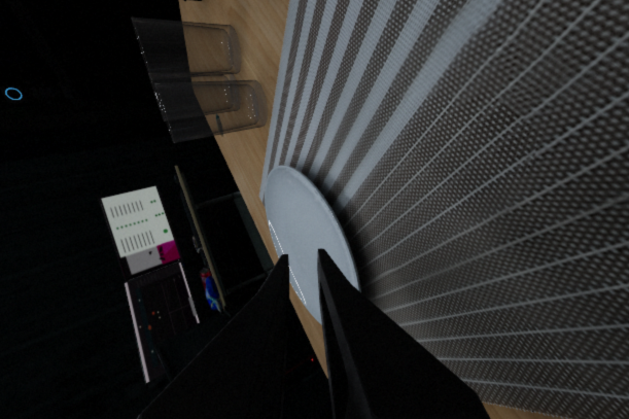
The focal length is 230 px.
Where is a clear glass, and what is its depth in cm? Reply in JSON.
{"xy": [226, 113], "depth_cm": 26.0}
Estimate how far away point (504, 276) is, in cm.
11.1
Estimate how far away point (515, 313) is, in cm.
11.2
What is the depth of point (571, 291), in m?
0.092
